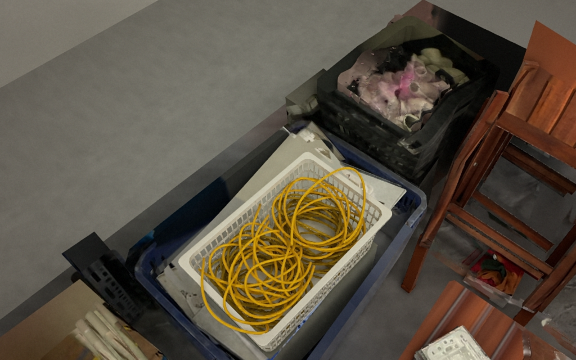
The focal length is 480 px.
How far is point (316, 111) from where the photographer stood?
1.398 m

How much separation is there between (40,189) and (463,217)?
1342 millimetres

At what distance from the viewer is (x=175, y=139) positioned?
1.728m

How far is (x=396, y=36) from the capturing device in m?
1.348

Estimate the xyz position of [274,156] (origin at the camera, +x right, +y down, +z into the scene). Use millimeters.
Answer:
(-39, -66, 1358)

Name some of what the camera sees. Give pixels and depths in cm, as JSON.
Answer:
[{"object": "yellow cable coil", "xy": [289, 256], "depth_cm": 97.4}, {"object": "loose yellow wire", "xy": [364, 185], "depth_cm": 104.6}, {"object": "folding wooden chair", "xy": [534, 111], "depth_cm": 101.1}, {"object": "white plastic basket", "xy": [264, 342], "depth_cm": 86.4}]

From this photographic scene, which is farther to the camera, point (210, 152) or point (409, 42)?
point (210, 152)

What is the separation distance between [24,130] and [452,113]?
1.505 m

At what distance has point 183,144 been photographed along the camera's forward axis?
5.621 feet

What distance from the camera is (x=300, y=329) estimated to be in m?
1.038

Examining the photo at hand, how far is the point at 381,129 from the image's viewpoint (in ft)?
4.032

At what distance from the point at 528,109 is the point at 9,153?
65.40 inches

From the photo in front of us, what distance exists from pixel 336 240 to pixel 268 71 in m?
1.084

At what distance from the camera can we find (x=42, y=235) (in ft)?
4.976

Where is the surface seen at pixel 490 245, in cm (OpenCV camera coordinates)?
(51.1, 16.5, 121.0)

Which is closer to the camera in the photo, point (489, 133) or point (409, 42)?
point (489, 133)

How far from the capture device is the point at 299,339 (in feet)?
3.561

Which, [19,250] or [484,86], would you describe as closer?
[484,86]
